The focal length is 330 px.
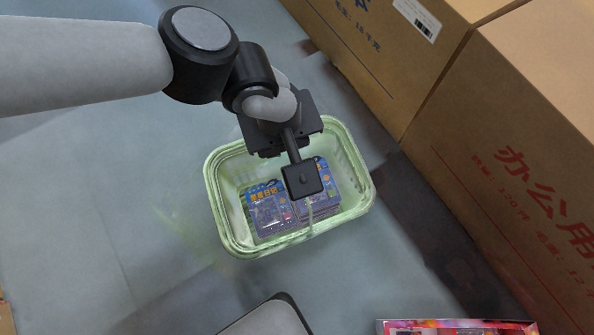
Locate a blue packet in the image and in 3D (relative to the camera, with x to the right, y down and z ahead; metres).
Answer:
(274, 196), at (-0.055, 0.068, 0.792)

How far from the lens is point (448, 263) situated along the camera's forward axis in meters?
0.78

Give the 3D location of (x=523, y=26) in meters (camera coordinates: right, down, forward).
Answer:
(0.346, -0.216, 0.494)

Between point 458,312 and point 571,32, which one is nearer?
point 571,32

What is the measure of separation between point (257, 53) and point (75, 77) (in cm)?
15.6

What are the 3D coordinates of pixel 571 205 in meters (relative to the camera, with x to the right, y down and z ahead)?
(0.416, 0.058, 0.495)

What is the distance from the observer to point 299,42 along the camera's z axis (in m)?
1.02

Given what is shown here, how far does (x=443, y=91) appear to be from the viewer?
623mm

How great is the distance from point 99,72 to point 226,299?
64.6cm

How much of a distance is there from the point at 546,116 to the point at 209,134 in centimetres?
74.3

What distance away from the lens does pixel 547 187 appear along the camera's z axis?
517 mm

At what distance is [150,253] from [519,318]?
33.74 inches

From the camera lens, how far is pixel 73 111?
93.8cm

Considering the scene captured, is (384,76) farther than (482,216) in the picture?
Yes

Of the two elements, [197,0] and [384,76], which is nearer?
[384,76]

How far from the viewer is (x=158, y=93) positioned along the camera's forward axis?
0.96 meters

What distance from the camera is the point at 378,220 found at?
81.4 cm

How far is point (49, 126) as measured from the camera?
0.92 metres
